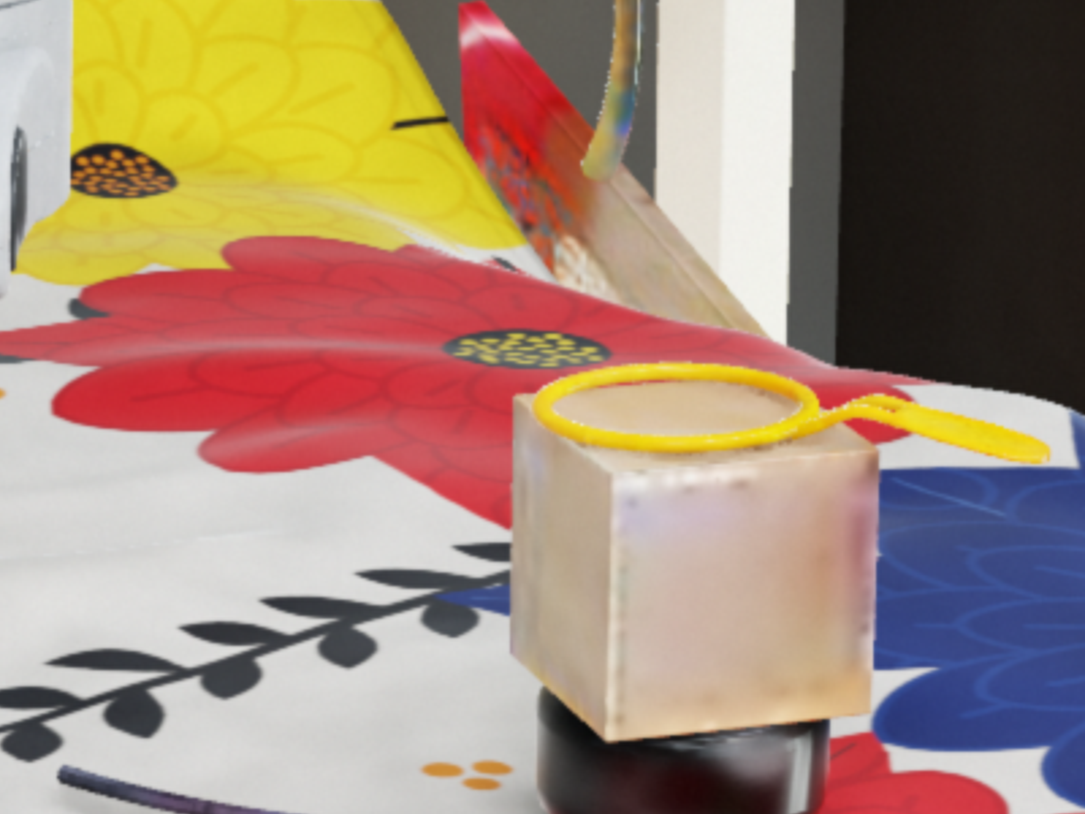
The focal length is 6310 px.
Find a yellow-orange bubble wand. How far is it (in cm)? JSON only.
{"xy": [1007, 446], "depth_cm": 127.1}
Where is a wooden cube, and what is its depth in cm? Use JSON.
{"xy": [674, 552], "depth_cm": 127.9}
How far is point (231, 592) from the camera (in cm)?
146.7
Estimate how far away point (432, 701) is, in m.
1.403
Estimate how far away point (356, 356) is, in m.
1.648
